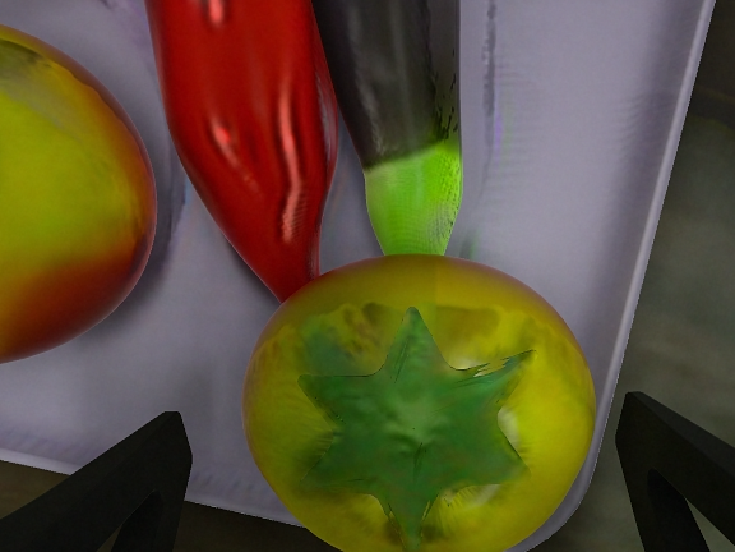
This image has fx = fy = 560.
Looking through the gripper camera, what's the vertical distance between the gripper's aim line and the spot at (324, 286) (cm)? From the hand camera's perspective, the spot at (324, 286) is offset from the gripper centerline by 2.6 cm up.
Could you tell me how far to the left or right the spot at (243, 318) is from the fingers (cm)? The horizontal offset in the image from the tool tip to the spot at (243, 318) is 4.3 cm to the left.
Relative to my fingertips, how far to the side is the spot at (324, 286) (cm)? The lateral offset of the spot at (324, 286) from the gripper fingertips is 1.5 cm to the left.
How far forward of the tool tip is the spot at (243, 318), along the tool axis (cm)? Depth-wise, along the approach, the spot at (243, 318) lies in front of the fingers by 4.3 cm.
